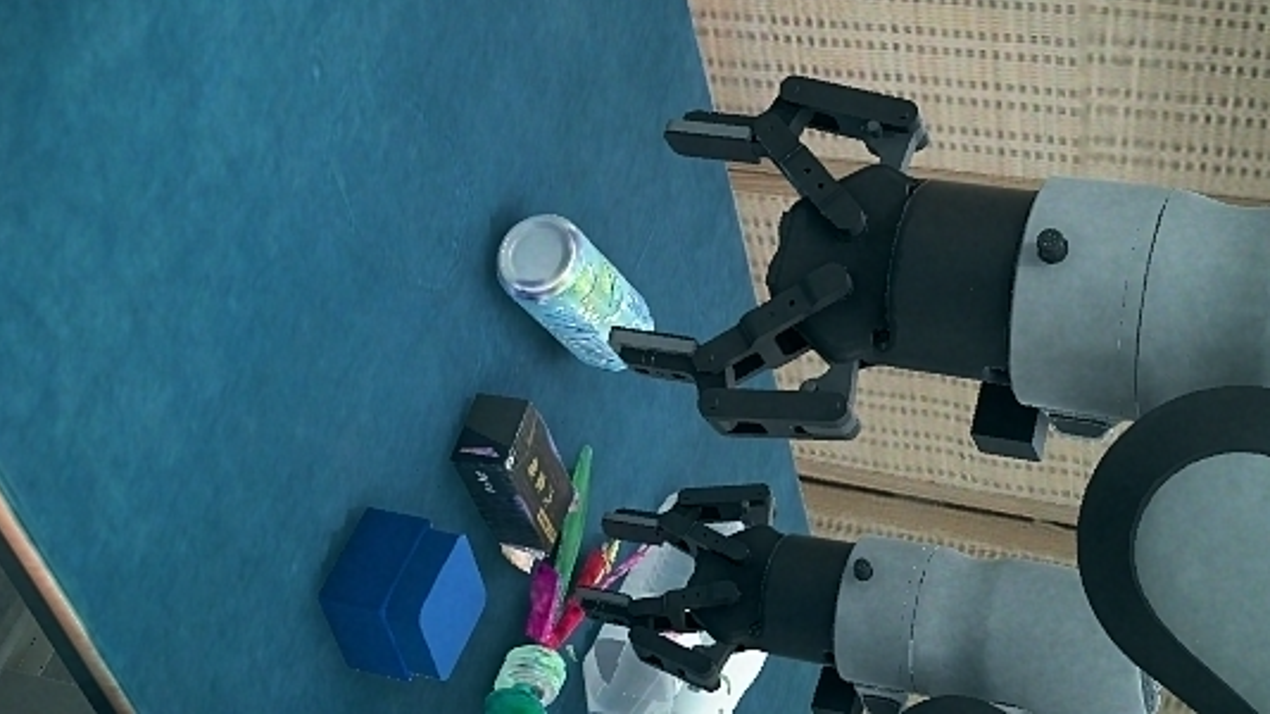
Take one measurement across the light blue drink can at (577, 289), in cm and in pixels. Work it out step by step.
Real size ~ 5.7 cm
Edges: (542, 325), (608, 259)
Apparent size = sqrt((608 - 542)**2 + (325 - 259)**2) = 93 px
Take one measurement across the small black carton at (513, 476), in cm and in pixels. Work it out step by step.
Real size ~ 6.3 cm
Edges: (472, 499), (558, 452)
Apparent size = sqrt((558 - 472)**2 + (499 - 452)**2) = 98 px
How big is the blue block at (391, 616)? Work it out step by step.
Real size ~ 9.1 cm
Edges: (365, 670), (436, 528)
Apparent size = sqrt((436 - 365)**2 + (670 - 528)**2) = 159 px
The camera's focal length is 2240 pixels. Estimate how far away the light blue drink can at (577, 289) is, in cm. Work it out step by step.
Depth = focal length * real size / apparent size = 2240 * 5.7 / 93 = 137.3 cm
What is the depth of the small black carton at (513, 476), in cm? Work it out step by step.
Depth = focal length * real size / apparent size = 2240 * 6.3 / 98 = 144.0 cm
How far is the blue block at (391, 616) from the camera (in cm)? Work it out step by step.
Depth = focal length * real size / apparent size = 2240 * 9.1 / 159 = 128.2 cm
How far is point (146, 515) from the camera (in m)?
1.044
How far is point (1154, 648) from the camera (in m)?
0.703
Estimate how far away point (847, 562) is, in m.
1.308
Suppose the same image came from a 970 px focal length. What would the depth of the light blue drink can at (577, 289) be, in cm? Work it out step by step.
Depth = focal length * real size / apparent size = 970 * 5.7 / 93 = 59.5 cm
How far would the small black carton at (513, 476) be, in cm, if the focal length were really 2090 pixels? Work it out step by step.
Depth = focal length * real size / apparent size = 2090 * 6.3 / 98 = 134.4 cm
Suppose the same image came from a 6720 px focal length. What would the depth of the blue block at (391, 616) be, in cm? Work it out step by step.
Depth = focal length * real size / apparent size = 6720 * 9.1 / 159 = 384.6 cm
